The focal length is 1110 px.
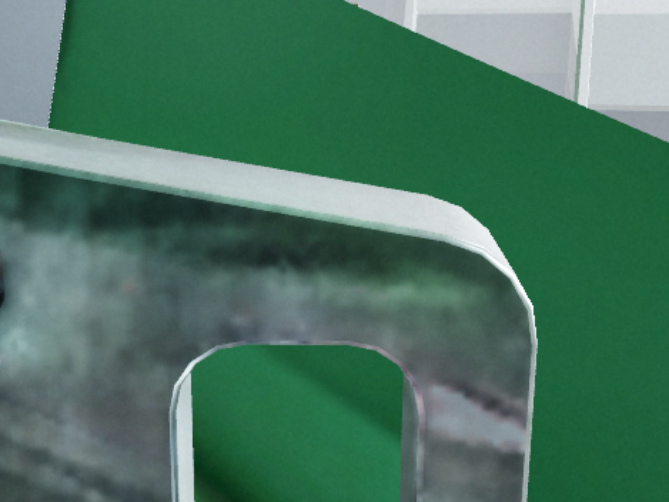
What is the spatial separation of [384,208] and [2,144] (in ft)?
0.155

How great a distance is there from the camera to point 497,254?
13.6 centimetres

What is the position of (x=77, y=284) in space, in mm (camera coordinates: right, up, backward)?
(-31, -4, -132)

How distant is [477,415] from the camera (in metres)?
0.138

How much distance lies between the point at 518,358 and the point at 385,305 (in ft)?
0.057

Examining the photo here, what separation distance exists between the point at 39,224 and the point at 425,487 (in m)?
0.058

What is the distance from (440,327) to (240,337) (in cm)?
2.4

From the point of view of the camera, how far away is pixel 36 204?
0.423 ft

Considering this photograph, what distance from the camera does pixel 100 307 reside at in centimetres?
13.3

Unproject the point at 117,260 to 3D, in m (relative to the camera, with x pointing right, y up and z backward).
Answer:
(-0.026, -0.001, -0.131)

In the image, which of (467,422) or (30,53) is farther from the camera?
(30,53)

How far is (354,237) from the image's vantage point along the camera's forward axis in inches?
5.17

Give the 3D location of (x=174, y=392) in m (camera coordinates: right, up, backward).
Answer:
(-0.020, -0.018, -0.136)

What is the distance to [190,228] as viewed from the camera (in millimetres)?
130

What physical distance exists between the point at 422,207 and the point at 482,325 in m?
0.018

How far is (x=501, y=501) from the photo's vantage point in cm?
14.2

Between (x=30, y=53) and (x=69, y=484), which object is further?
(x=30, y=53)

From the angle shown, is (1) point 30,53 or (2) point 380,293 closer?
(2) point 380,293

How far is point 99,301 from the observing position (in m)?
0.133

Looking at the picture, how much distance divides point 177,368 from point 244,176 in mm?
26

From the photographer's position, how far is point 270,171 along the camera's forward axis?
0.147 m
